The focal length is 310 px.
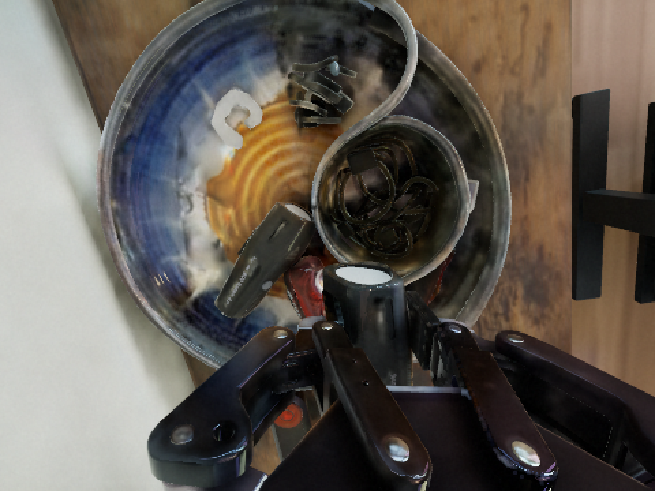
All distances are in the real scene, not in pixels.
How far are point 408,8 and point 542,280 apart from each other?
232 mm

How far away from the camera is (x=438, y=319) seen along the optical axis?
13.4 cm

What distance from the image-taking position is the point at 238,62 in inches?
8.08

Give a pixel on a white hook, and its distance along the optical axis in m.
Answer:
[223, 128], 0.220 m

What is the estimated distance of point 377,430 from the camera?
0.222 ft

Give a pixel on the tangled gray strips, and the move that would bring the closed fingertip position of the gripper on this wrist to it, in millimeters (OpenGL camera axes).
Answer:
(311, 78), offset (-31, 137, -27)

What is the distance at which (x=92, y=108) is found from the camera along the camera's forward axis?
0.759ft

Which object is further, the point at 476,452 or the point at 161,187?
the point at 161,187

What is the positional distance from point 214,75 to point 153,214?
11.3 cm

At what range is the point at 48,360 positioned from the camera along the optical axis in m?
0.163

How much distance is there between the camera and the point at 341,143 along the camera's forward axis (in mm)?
188

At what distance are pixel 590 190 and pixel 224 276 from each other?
103.4cm

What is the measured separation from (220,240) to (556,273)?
10.89 inches

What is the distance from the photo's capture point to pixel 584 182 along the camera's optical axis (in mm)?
897

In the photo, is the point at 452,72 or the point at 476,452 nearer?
the point at 476,452

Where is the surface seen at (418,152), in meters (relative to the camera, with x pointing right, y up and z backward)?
(0.061, 0.065, -0.221)

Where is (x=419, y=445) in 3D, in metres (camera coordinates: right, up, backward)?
(0.018, -0.041, -0.065)

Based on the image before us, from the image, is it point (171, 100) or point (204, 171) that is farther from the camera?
point (204, 171)

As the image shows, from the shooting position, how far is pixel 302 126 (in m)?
0.217
